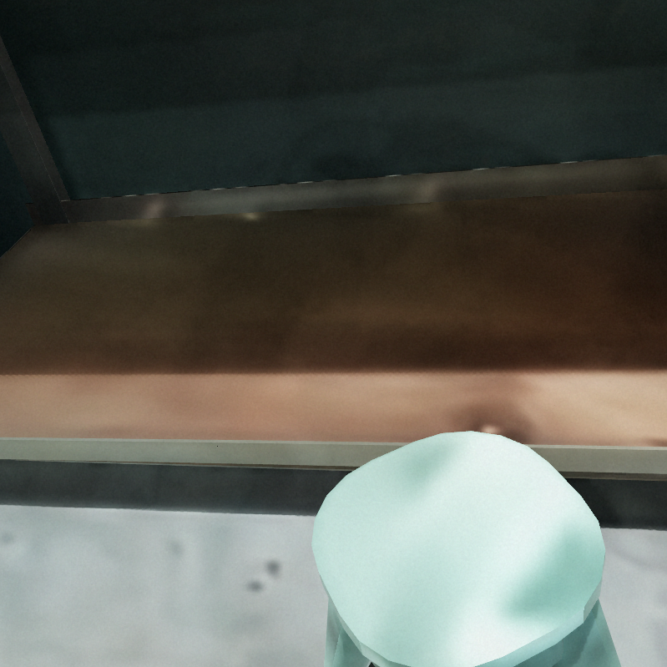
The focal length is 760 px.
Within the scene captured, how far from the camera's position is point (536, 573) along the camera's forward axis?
1.521 ft

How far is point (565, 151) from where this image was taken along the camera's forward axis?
3.943ft

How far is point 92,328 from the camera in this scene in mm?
1061

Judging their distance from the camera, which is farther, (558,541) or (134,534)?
(134,534)

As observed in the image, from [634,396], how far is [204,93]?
33.09 inches

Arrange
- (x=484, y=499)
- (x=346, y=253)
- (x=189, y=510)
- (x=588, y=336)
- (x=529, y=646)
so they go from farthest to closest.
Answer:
(x=346, y=253), (x=189, y=510), (x=588, y=336), (x=484, y=499), (x=529, y=646)

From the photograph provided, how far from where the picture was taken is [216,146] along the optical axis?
51.33 inches

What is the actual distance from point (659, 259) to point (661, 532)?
358 mm

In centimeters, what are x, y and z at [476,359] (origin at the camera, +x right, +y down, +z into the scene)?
(16.3, 2.9, 86.2)

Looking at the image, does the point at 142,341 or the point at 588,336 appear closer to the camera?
the point at 588,336

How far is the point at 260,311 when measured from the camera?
3.347 ft

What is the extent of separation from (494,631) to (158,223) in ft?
3.309

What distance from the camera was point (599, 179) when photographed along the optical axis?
110.6cm

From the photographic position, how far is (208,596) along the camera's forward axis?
0.813 meters

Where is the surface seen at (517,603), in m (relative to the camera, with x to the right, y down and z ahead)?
(0.110, 0.160, 0.450)

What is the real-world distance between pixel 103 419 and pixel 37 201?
2.009ft

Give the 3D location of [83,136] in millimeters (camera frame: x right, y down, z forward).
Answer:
(-437, -344, 1337)

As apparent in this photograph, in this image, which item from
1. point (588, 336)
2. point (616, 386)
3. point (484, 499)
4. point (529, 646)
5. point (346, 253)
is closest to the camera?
point (529, 646)

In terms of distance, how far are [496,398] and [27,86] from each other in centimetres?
97.8

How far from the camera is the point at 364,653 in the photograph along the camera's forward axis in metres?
0.464

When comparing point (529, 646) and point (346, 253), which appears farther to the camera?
point (346, 253)

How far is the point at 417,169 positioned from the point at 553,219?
10.93 inches

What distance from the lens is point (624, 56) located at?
1.100m
